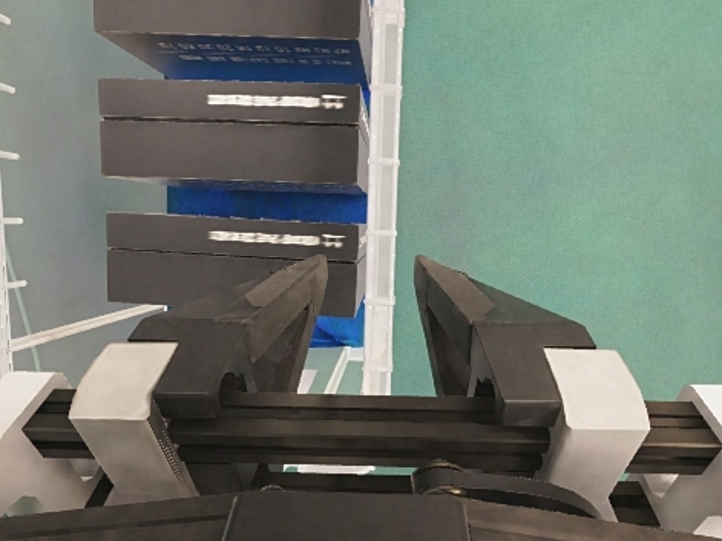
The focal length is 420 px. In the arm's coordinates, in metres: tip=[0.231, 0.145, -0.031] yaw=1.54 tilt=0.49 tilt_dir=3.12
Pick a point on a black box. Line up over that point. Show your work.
Black box: at (302, 169)
Where the gripper would land: (377, 262)
Gap right in the image ≈ -0.041 m
Gap up in the image ≈ 0.044 m
Image right, in the arm's axes = (cos(yaw), sin(yaw)) = (cos(1.54), sin(1.54)) = (0.031, 1.000)
Image up, in the arm's axes = (-sin(yaw), cos(yaw)) = (-1.000, 0.031)
Move = gap right × image right + gap up × image up = -0.041 × (0.031, 1.000) + 0.044 × (-1.000, 0.031) = (-0.045, -0.040) m
New position = tip + move = (0.231, 0.145) + (-0.045, -0.040) = (0.186, 0.105) m
Distance to move = √((-0.045)² + (-0.040)²) = 0.060 m
Lined up already (within 0.02 m)? 0.060 ≥ 0.02, so no
